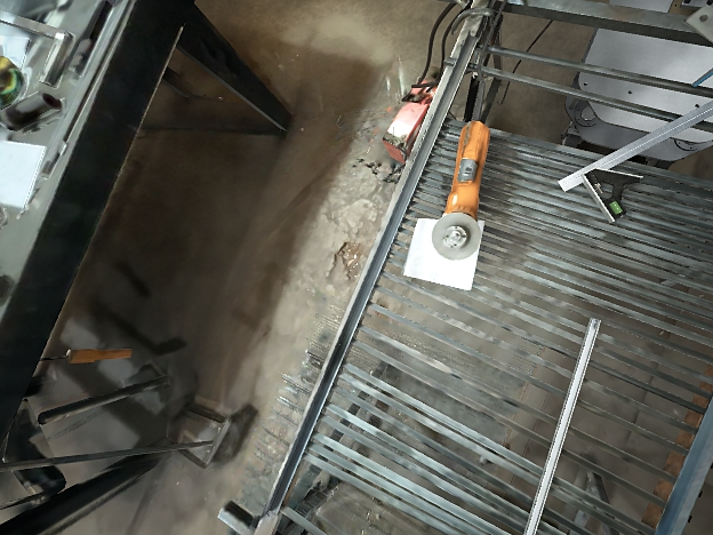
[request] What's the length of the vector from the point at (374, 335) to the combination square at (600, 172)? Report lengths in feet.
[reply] 1.9 ft
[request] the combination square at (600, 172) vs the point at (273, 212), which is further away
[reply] The point at (273, 212)
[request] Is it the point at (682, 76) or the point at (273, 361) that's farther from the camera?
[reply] The point at (273, 361)
